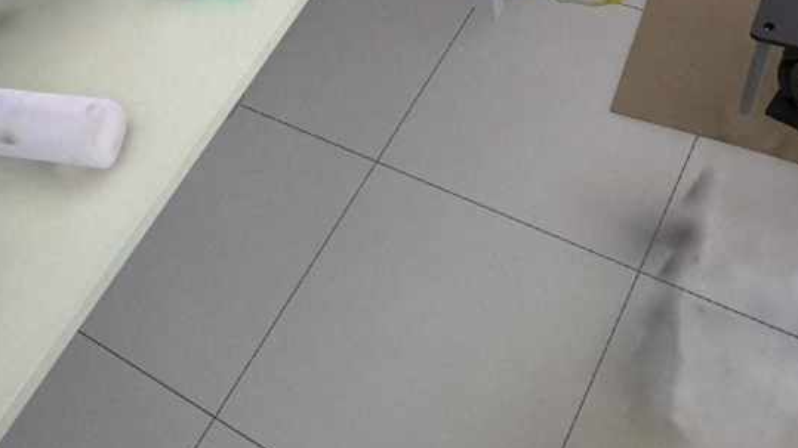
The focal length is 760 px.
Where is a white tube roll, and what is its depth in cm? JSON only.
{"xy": [25, 116], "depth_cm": 39.7}
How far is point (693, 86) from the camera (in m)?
1.279
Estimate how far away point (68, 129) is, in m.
0.388
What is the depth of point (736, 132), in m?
1.221
